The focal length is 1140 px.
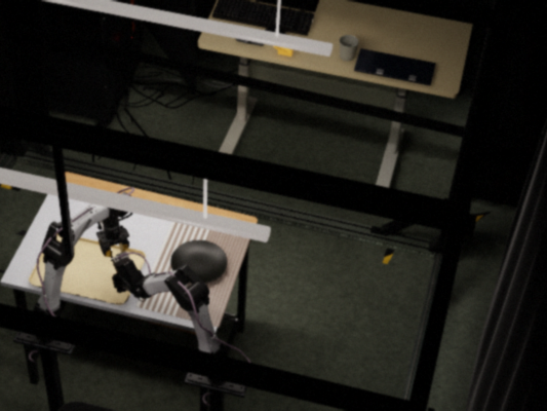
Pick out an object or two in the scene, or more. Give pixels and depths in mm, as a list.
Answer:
- folder (389, 68): 4937 mm
- grey pot (347, 44): 4994 mm

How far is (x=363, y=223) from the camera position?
5386mm

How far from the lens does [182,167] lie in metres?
2.954

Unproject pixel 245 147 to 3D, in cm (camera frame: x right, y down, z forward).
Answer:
(-13.8, -28.9, 569.6)

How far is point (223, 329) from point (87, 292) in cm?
94.9

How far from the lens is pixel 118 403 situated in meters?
4.639

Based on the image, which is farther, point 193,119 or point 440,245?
point 193,119

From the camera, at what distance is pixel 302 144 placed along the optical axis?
5.732m

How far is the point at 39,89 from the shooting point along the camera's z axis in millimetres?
5535

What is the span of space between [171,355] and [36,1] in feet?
9.778

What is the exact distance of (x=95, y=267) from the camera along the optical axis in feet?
13.772

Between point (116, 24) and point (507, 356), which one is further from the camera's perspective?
point (116, 24)

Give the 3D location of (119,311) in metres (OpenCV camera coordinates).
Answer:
(-0.550, 0.379, 4.081)

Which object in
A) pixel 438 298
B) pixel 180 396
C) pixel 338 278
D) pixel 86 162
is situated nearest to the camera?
pixel 438 298

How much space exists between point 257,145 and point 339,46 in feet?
2.831

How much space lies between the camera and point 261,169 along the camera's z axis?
298.5 centimetres

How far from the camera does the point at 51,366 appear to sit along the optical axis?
4.059m

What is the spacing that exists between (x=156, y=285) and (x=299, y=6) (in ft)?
6.316
